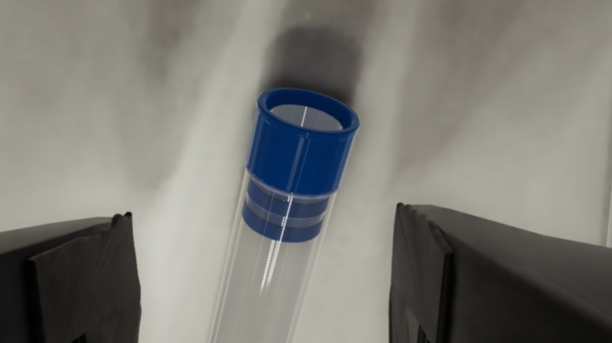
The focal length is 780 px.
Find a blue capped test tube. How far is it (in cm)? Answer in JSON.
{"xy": [261, 268], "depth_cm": 9.9}
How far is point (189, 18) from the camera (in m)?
0.096
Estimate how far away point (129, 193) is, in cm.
10.6
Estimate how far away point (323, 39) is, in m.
0.098
